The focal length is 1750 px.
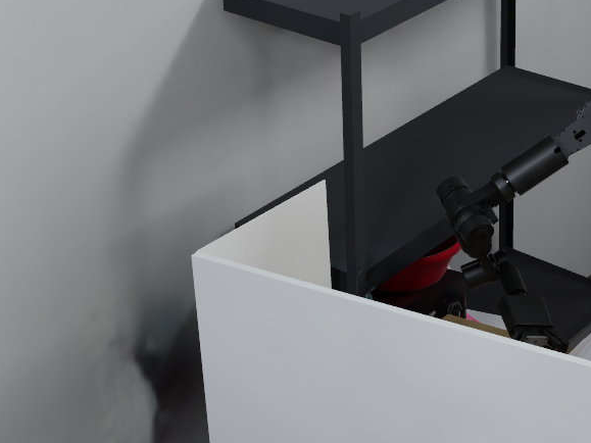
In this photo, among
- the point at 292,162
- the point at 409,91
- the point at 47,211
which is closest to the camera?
the point at 47,211

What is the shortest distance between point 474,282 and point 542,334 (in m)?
0.25

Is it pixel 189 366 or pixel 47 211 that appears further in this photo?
pixel 189 366

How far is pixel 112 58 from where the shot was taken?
3.64m

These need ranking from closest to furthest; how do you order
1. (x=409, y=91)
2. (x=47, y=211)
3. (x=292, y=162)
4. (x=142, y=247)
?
(x=47, y=211)
(x=142, y=247)
(x=292, y=162)
(x=409, y=91)

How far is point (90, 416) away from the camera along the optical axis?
380.7cm

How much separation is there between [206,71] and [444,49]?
39.40 inches

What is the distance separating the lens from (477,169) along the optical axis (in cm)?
421.9

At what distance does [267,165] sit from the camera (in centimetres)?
415.3

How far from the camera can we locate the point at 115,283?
378.8 cm

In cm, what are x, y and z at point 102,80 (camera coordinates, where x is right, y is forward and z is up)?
(-39.9, 362.7, 29.3)

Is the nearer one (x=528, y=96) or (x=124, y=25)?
(x=124, y=25)

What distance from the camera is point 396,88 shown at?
14.894ft

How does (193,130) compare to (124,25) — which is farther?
(193,130)

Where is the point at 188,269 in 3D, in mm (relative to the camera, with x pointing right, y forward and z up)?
(-244, 3985, -110)

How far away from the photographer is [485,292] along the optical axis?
4.83 meters

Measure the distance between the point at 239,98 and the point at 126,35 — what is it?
434 mm

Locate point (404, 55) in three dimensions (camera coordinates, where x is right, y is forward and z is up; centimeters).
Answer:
(28.2, 454.0, 42.8)

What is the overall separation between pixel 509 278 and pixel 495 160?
0.48 m

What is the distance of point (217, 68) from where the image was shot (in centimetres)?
392.8

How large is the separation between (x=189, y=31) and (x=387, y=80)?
82.2 centimetres

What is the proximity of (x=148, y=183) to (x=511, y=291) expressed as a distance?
32.55 inches

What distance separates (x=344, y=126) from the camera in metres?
3.62
